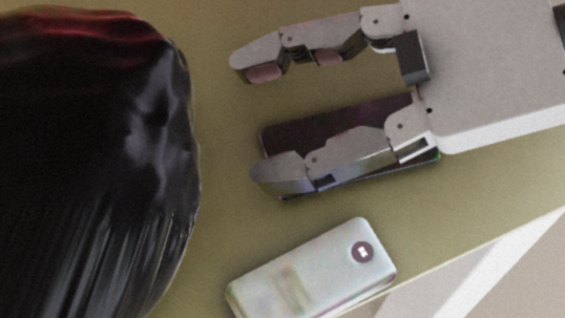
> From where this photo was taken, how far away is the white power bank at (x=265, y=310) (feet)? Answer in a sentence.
I'd estimate 3.9 ft.
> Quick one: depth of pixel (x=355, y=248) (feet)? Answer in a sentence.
It's roughly 4.0 ft from the lens.
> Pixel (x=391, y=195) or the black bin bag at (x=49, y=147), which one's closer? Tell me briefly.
Going with the black bin bag at (x=49, y=147).
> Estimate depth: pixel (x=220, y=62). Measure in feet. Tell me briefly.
Roughly 4.3 ft.
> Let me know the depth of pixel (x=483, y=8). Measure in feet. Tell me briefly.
3.9 ft from the camera.
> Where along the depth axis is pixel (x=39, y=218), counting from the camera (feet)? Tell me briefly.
Close to 3.4 ft.
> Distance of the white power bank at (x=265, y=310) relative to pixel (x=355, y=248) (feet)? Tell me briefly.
About 0.3 ft apart.
